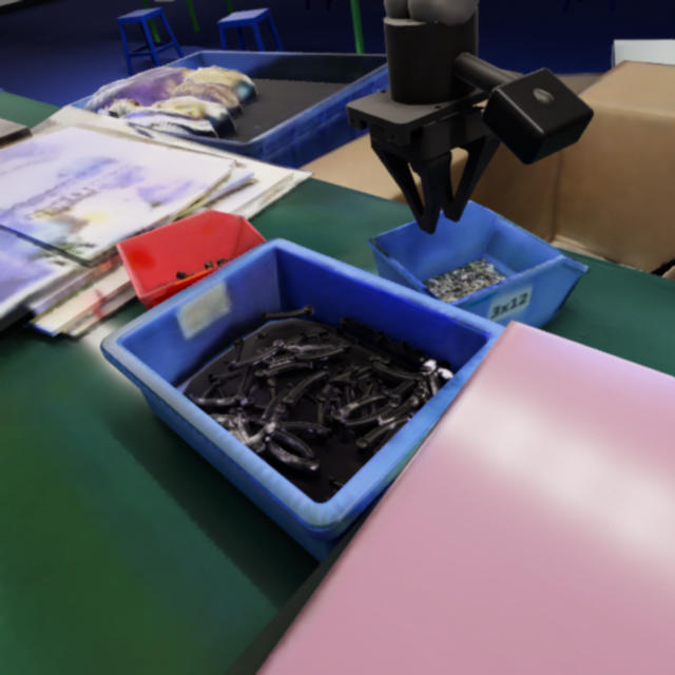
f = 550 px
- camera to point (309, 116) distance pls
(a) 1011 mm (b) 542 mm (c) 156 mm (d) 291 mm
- a
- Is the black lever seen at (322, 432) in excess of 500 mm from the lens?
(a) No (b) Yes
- a
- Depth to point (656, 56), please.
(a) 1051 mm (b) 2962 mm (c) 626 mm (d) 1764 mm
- d
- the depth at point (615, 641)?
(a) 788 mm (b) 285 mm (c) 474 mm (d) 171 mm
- d
